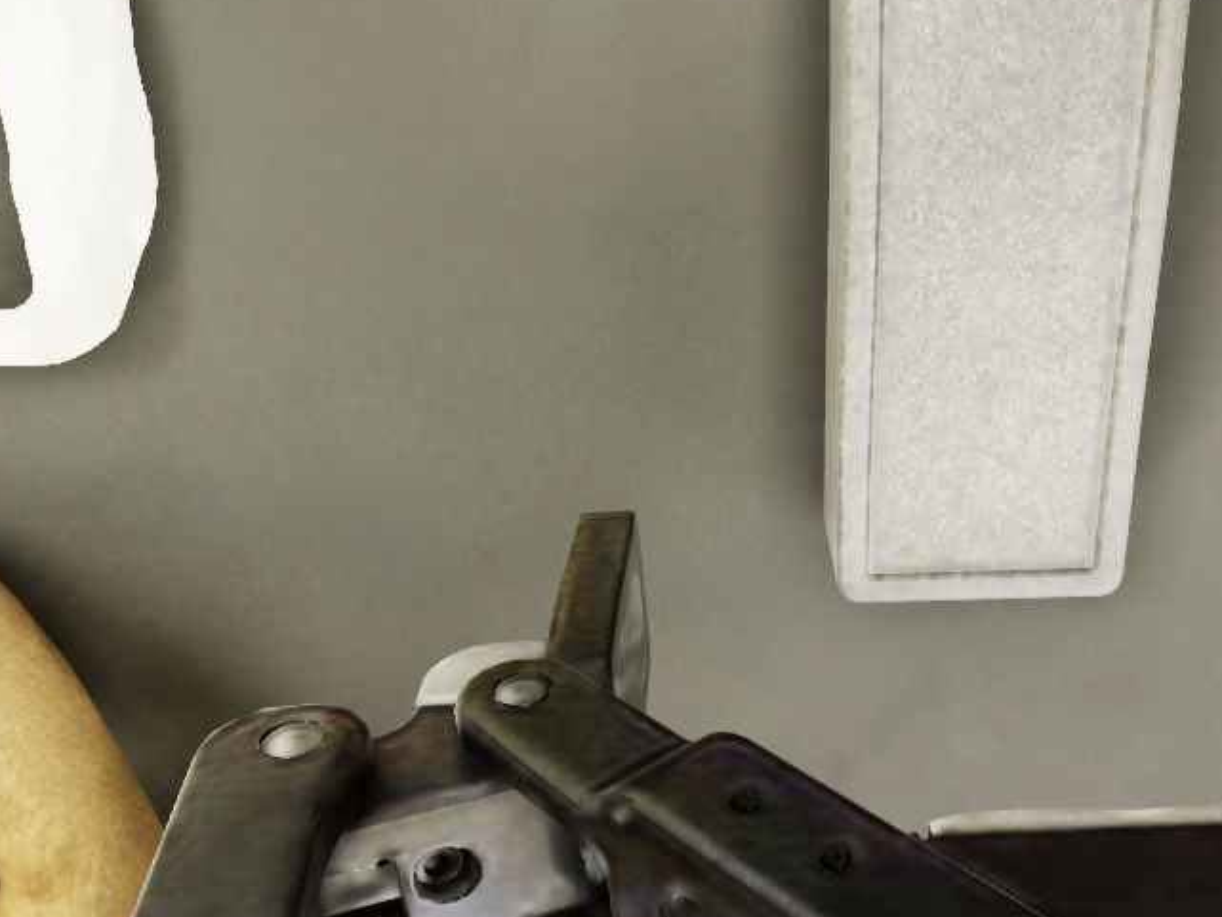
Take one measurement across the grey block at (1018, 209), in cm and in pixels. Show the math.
Real size ≈ 5.2 cm
Endpoints: (829, 208), (1166, 211)
Size in the image = √((1166 - 829)² + (211 - 208)²) = 337 px
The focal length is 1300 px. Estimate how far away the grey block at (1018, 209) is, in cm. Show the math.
Depth = focal length × real size / size in the image = 1300 × 5.2 / 337 = 20.1 cm
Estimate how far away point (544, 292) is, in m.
0.233
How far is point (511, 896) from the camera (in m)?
0.116
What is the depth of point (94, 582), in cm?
25.5
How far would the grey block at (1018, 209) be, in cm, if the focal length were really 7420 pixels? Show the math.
Depth = focal length × real size / size in the image = 7420 × 5.2 / 337 = 114.5 cm
